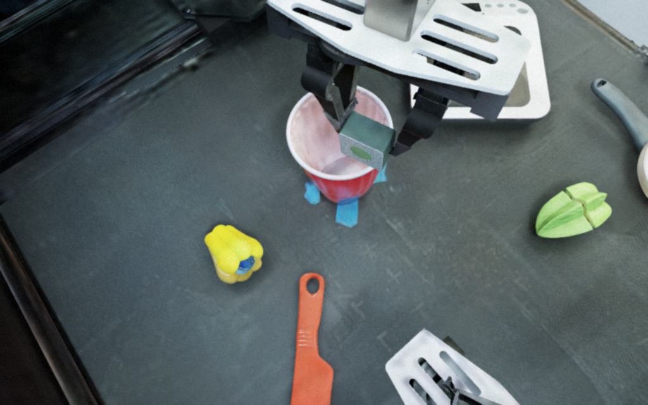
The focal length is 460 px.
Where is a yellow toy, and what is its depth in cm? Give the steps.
Position in the image: (230, 242)
Edge pixels: (213, 256), (250, 237)
Size in pixels = √((250 − 213)² + (256 − 237)²) = 42 px
Real size ≈ 4.2 cm
Depth = focal length × real size / size in pixels = 460 × 4.2 / 42 = 46.0 cm
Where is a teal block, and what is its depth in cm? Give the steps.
Position in the image: (365, 132)
Edge pixels: (341, 128), (389, 151)
Size in pixels = √((389 − 341)² + (151 − 128)²) = 53 px
Real size ≈ 4.0 cm
Depth = focal length × real size / size in pixels = 460 × 4.0 / 53 = 34.7 cm
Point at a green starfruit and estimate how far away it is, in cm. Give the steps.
Position in the image: (566, 217)
Edge pixels: (550, 199), (567, 236)
Size in pixels = √((567 − 550)² + (236 − 199)²) = 41 px
Real size ≈ 4.2 cm
Depth = focal length × real size / size in pixels = 460 × 4.2 / 41 = 47.1 cm
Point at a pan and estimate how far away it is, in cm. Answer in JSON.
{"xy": [634, 121], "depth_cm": 50.4}
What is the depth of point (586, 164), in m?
0.522
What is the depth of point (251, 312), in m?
0.486
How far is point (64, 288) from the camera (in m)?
0.507
